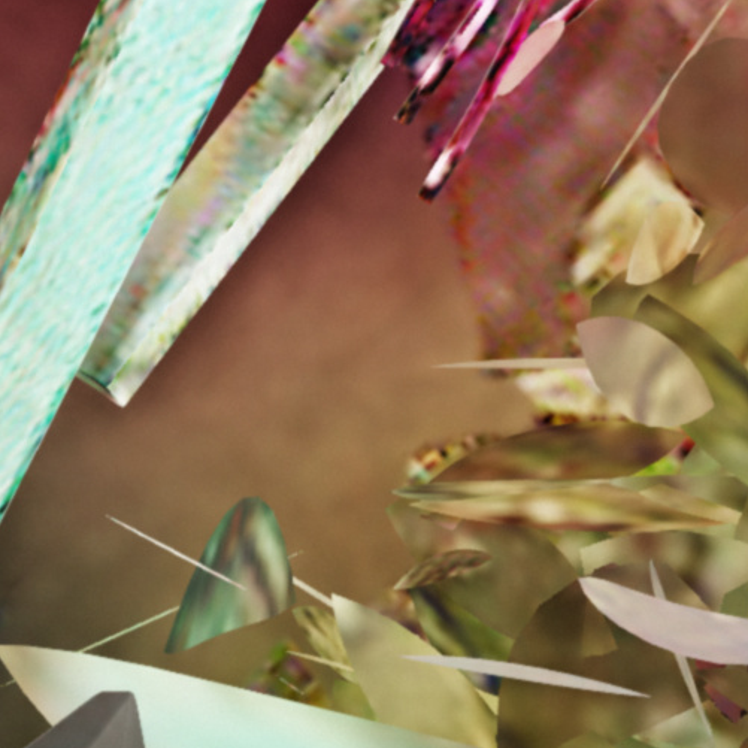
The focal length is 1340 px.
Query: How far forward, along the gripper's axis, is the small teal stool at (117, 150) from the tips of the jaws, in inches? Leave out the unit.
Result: 5.7
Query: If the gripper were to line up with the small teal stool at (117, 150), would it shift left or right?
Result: left
